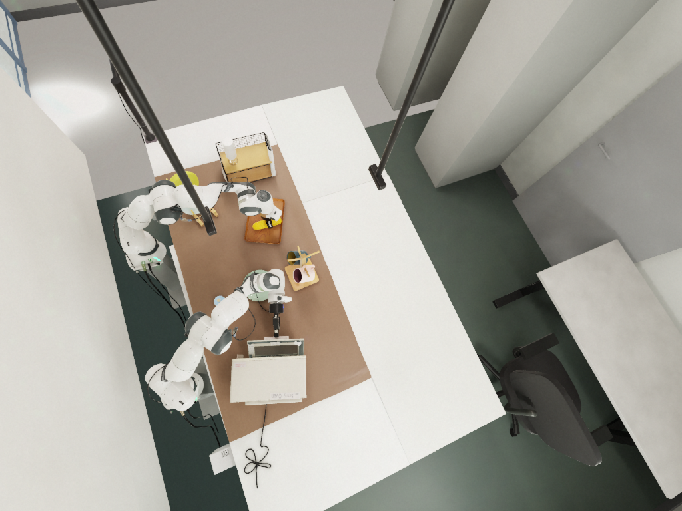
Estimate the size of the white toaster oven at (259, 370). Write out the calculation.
Physical span ≈ 35.5 cm
Edge pixels: (231, 371), (305, 369)
Apparent span = √((305 - 231)² + (371 - 369)²) = 74 px
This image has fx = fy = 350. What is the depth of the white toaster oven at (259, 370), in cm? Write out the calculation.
Distance = focal length · physical span / apparent span = 350 · 35.5 / 74 = 167.9 cm
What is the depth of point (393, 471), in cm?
182.3
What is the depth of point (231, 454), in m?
1.811
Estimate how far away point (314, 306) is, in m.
2.048
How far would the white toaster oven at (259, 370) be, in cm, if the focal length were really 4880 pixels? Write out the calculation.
Distance = focal length · physical span / apparent span = 4880 · 35.5 / 74 = 2341.1 cm
